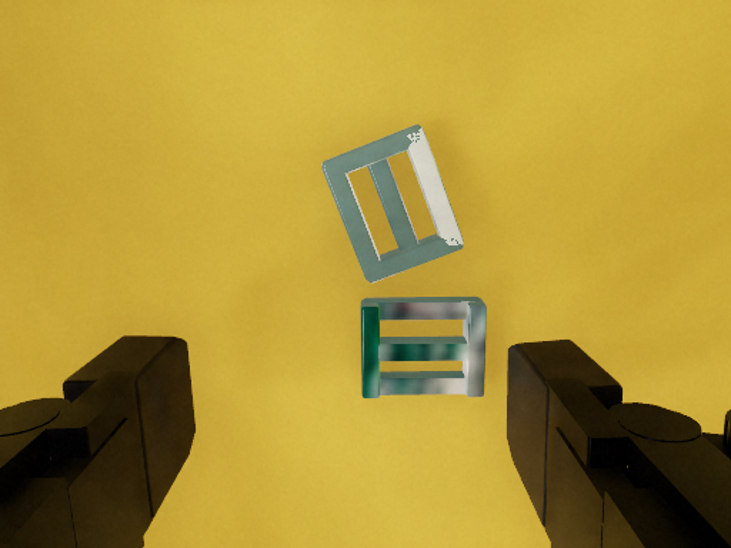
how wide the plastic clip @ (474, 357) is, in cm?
approximately 1.9 centimeters
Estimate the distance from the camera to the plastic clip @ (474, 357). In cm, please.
approximately 9.8 centimeters
